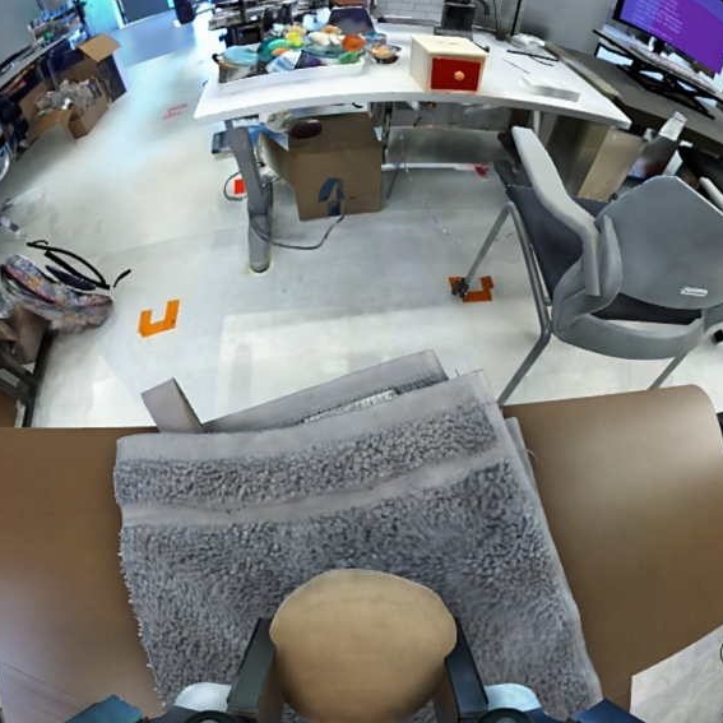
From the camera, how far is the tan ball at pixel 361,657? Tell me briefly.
Roughly 66 mm.

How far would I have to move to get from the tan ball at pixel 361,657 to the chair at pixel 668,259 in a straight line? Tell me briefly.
Around 652 mm.

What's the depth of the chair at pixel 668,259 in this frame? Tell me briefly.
About 447 mm from the camera.

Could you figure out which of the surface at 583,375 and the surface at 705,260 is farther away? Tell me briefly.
The surface at 583,375.

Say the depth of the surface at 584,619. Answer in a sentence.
The depth is 122 mm.

